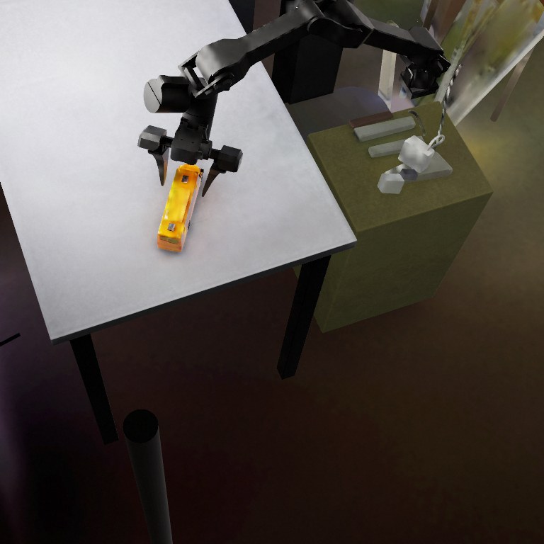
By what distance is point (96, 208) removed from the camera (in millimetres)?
1506

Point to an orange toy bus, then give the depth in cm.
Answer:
(173,221), 144.1 cm

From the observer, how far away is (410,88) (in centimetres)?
169.6

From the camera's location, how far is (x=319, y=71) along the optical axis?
226.3 centimetres

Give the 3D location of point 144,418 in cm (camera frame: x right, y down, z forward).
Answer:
(-8.0, 9.2, 49.6)

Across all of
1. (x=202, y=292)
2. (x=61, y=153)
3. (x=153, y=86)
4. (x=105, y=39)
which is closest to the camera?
(x=153, y=86)

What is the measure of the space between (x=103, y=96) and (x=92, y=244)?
1.168 feet

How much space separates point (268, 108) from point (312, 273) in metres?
0.36

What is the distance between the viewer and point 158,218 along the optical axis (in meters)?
1.51

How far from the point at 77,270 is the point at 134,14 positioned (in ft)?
2.14

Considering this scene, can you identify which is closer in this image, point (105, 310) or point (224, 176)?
point (105, 310)

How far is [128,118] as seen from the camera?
1.62 m

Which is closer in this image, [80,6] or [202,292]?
[202,292]

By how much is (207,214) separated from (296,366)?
72.6 cm

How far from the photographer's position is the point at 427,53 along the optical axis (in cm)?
157.5

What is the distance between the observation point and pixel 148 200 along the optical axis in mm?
1525

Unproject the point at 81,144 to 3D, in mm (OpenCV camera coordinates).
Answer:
(-378, -254, 1575)

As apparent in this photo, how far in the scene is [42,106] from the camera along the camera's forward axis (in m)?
1.61
